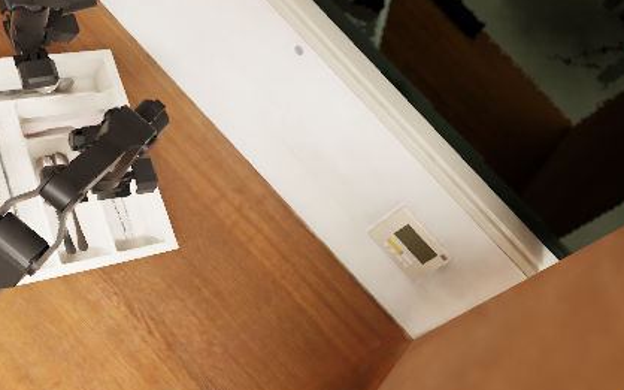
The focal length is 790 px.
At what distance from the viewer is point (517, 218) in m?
1.383

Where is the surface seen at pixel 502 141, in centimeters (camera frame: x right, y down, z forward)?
(31.1, -8.9, 131.2)

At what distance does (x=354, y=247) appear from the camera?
160.4 centimetres

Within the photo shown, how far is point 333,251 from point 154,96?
19.39 inches

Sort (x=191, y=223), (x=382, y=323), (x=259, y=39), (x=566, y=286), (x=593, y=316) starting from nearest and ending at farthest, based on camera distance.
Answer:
(x=593, y=316) → (x=566, y=286) → (x=259, y=39) → (x=191, y=223) → (x=382, y=323)

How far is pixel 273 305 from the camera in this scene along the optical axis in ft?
5.033

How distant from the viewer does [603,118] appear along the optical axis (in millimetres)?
1185

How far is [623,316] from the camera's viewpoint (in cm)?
96.5

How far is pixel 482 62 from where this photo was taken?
49.09 inches

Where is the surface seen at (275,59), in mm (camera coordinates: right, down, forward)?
(-67, -249, 1431)

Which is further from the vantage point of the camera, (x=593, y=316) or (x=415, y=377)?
(x=415, y=377)

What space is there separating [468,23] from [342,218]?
0.505 meters

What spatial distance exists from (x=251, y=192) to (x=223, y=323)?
0.291 m

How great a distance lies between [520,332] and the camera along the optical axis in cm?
119.6

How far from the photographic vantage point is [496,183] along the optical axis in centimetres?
136.9

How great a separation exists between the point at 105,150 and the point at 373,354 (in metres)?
0.781

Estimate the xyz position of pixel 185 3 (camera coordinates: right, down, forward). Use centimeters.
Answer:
(-24.2, -36.7, 148.6)

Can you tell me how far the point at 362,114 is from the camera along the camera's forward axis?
1385 millimetres

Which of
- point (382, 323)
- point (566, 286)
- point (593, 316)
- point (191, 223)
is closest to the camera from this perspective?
point (593, 316)

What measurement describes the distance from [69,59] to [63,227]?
62.6cm

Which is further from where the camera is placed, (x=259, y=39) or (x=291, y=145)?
(x=291, y=145)

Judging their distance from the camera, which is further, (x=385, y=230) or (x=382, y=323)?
(x=382, y=323)

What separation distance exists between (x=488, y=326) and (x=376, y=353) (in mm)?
328
